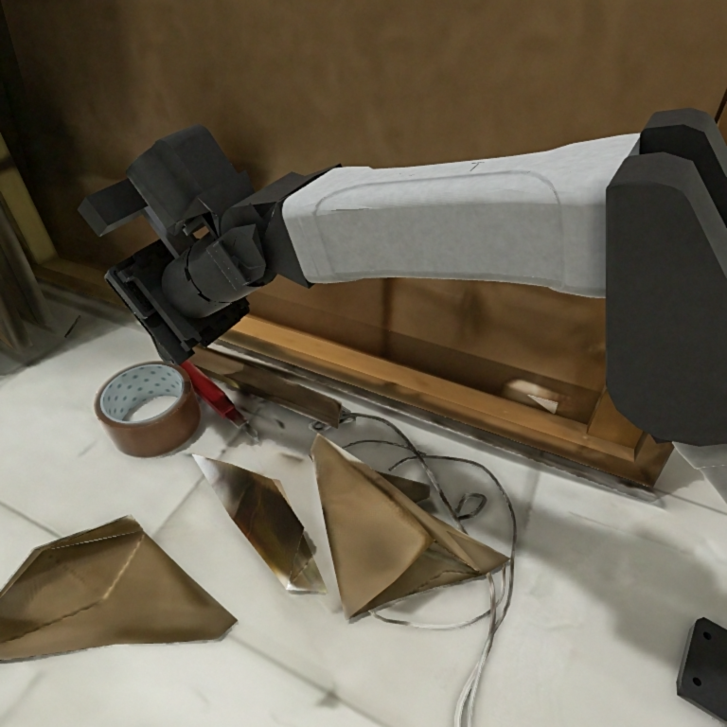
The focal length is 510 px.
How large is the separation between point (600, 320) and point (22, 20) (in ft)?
2.432

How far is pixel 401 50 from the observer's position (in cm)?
43.7

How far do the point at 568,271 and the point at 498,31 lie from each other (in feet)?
0.923

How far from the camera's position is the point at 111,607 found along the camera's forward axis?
17.11 inches

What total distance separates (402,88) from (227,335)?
0.362 m

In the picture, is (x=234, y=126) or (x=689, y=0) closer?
(x=689, y=0)

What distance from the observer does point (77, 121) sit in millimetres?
645

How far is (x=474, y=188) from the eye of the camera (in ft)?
0.777

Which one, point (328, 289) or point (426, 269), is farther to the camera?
point (328, 289)

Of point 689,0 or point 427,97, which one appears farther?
point 427,97

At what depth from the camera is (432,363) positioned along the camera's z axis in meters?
0.579

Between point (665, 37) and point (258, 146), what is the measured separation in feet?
1.231

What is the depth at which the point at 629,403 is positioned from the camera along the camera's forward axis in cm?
23.3

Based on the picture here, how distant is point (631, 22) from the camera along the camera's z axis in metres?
0.362

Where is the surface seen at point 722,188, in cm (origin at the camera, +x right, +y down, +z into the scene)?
(15.5, -7.5, 21.9)

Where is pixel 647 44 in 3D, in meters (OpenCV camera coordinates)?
(0.204, -0.229, 0.363)

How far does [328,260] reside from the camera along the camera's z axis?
30.4cm
